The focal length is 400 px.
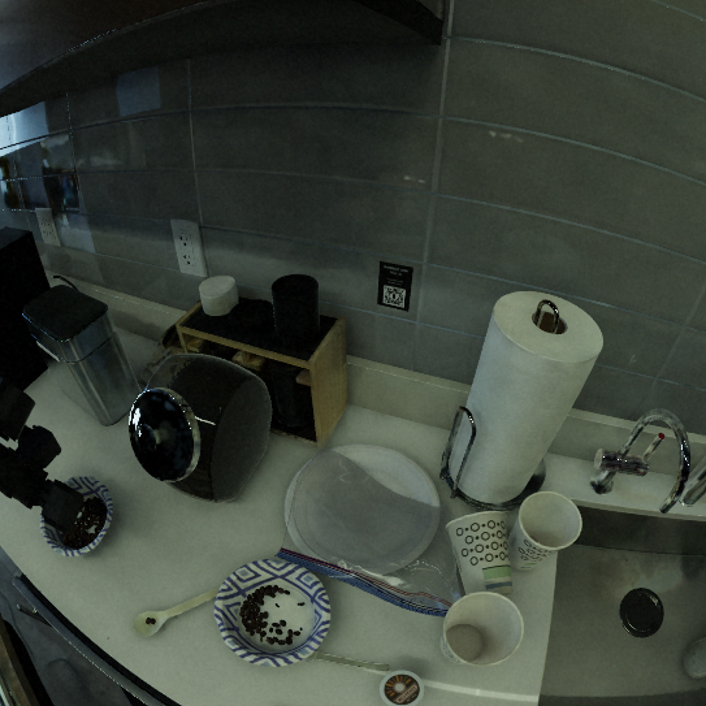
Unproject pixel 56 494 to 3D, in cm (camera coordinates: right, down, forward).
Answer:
(-39.3, 18.9, 39.7)

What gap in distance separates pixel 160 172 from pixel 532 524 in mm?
854

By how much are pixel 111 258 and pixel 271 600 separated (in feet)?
2.640

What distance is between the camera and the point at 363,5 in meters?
0.169

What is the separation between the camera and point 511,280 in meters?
0.505

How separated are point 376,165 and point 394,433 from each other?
45.0cm

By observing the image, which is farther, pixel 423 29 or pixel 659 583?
pixel 659 583

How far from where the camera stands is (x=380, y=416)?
729mm

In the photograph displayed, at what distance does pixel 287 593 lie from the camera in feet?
1.538

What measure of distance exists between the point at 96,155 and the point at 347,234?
59.7 centimetres

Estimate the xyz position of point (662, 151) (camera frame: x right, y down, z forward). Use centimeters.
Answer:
(36.0, -23.6, 31.8)

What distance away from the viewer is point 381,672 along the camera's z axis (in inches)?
15.20

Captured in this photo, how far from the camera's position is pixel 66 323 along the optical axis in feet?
1.903

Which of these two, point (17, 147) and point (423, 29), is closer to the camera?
point (423, 29)

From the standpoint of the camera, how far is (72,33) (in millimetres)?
160

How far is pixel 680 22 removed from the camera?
0.212 m

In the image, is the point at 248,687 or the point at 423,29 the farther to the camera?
the point at 248,687
